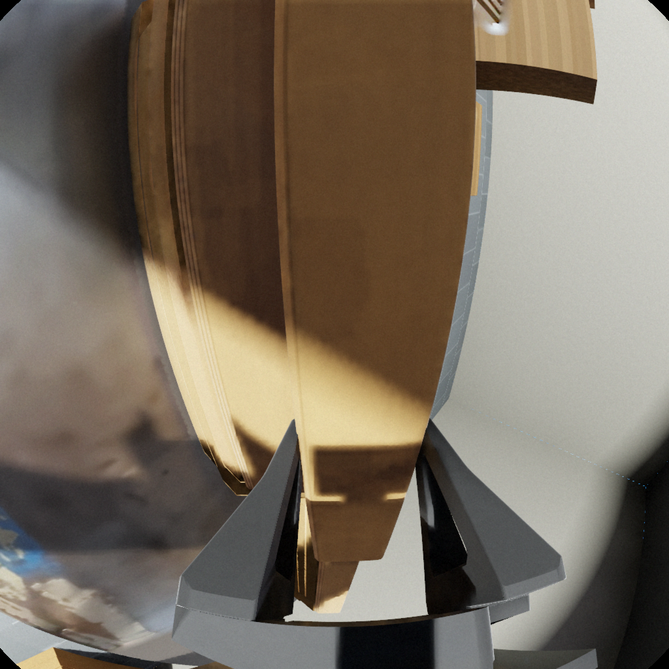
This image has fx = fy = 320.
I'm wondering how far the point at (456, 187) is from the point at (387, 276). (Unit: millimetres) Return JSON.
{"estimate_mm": 28}
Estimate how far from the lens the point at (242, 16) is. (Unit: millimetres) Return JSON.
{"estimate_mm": 78}
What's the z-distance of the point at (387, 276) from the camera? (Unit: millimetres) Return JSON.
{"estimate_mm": 76}
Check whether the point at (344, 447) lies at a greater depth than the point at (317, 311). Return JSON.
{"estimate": true}
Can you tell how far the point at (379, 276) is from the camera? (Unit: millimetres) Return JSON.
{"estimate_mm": 76}
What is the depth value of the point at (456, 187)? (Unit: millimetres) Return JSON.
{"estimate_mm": 64}
